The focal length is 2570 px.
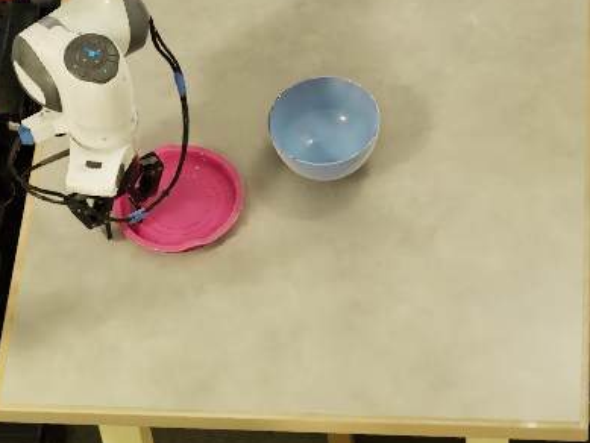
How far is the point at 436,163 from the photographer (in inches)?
135.86

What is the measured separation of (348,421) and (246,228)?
1.084 feet

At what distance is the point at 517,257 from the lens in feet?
11.00

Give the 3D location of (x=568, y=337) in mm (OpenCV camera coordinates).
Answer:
(347, 148, 3275)

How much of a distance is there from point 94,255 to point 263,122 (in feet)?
1.01

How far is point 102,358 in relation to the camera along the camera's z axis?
330.3 centimetres

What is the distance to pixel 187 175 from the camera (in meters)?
3.46

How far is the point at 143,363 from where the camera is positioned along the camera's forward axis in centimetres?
329.4

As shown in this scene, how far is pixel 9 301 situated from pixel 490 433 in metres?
0.66

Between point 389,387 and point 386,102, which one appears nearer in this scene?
point 389,387

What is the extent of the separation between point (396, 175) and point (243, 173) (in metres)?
0.21

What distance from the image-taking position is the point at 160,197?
3.28 meters

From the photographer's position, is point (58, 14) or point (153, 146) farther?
point (153, 146)

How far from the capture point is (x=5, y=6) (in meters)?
3.66

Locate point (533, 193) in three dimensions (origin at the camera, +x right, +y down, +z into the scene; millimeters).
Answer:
(316, -37, 3411)

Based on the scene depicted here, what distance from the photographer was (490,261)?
3351 mm
